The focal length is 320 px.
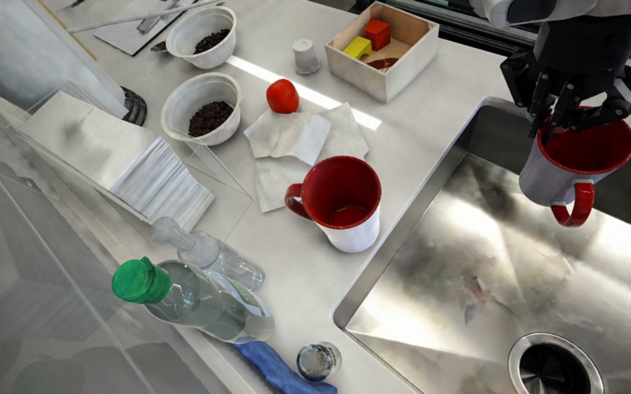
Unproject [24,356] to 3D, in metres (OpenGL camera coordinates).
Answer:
(-0.147, -0.081, -0.163)

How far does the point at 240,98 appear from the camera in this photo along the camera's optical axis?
54.0 centimetres

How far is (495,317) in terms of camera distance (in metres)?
0.517

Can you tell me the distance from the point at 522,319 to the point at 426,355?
16.2 cm

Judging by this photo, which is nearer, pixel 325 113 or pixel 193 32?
pixel 325 113

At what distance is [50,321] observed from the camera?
0.202 meters

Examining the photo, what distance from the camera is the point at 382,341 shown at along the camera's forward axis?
0.528 metres

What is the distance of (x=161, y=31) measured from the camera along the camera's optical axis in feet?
2.578

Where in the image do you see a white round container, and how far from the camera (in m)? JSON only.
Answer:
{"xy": [193, 23], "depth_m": 0.700}

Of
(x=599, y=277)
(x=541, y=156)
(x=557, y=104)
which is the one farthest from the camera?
(x=599, y=277)

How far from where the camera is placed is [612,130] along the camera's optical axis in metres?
0.365

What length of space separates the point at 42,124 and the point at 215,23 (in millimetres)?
412

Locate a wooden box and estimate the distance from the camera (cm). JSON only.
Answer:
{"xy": [407, 45], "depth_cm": 58.1}

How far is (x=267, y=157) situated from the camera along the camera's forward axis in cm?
54.0

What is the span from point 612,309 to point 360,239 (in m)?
0.424

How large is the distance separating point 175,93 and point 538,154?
0.568m

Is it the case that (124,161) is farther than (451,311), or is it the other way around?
(451,311)

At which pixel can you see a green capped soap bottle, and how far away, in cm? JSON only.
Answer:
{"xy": [250, 320], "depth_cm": 32.8}

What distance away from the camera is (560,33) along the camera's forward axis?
0.269m

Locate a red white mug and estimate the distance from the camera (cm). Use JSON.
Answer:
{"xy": [341, 210], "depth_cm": 46.3}

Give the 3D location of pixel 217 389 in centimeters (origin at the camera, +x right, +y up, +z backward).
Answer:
(-8.5, -16.7, -28.1)
